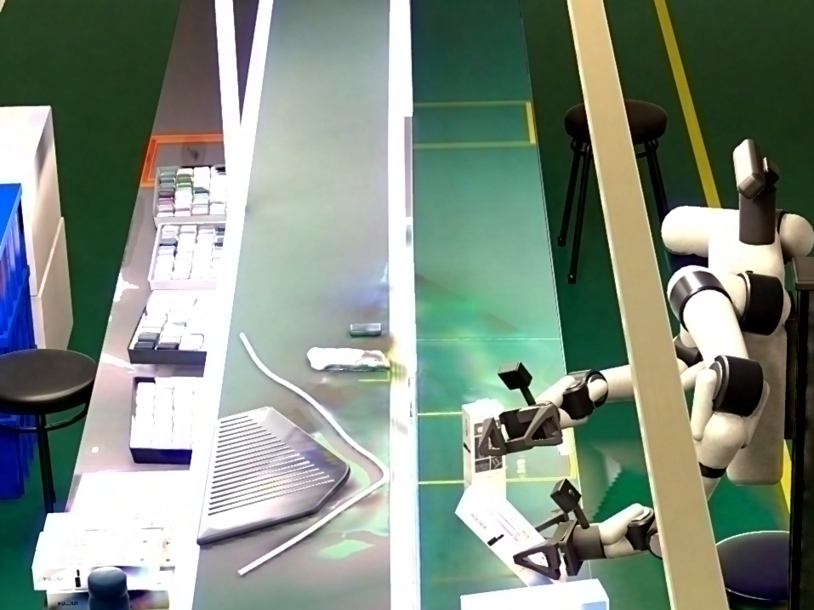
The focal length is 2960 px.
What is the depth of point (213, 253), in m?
6.32
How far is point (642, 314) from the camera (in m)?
3.36
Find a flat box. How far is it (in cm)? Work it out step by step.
Location: (52, 563)
Opposite edges: (32, 570), (158, 566)
Size in the image = √((158 − 32)² + (570 − 566)²) = 126 px
Real size ≈ 20.9 cm
Depth = focal length × real size ÷ size in the image = 2960 × 20.9 ÷ 126 = 491.0 cm
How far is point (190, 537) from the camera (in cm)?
441.4
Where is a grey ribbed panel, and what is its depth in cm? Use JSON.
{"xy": [291, 477], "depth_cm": 456.1}
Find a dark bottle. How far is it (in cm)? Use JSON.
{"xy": [113, 586], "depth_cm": 465.7}
